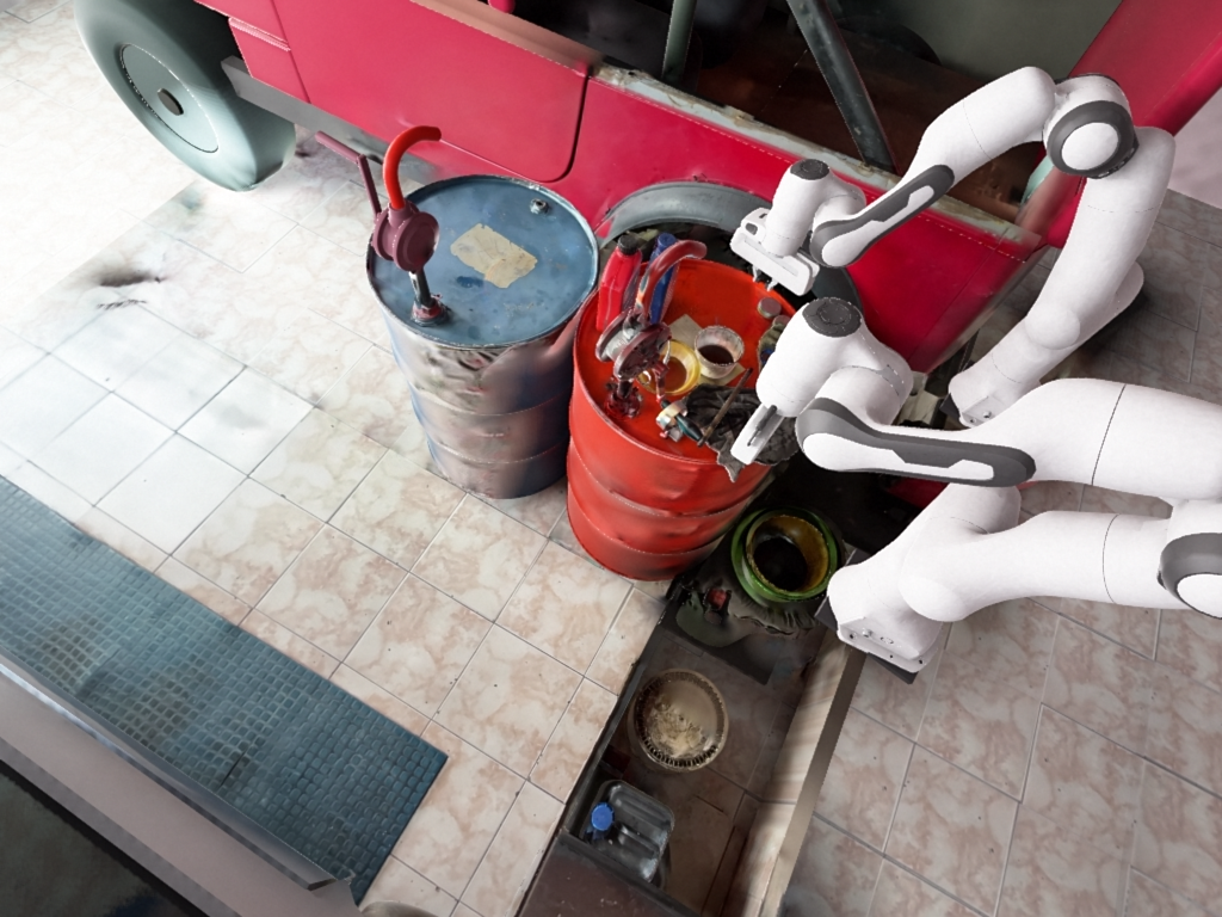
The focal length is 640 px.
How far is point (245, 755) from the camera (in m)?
1.78
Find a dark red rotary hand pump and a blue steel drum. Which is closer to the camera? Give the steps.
Dark red rotary hand pump: pixel (635, 351), depth ≈ 114.1 cm
Blue steel drum: pixel (468, 309), depth ≈ 151.9 cm
Comparison: 114.1 < 151.9
Answer: dark red rotary hand pump
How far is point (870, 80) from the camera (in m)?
2.17
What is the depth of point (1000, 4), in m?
2.21
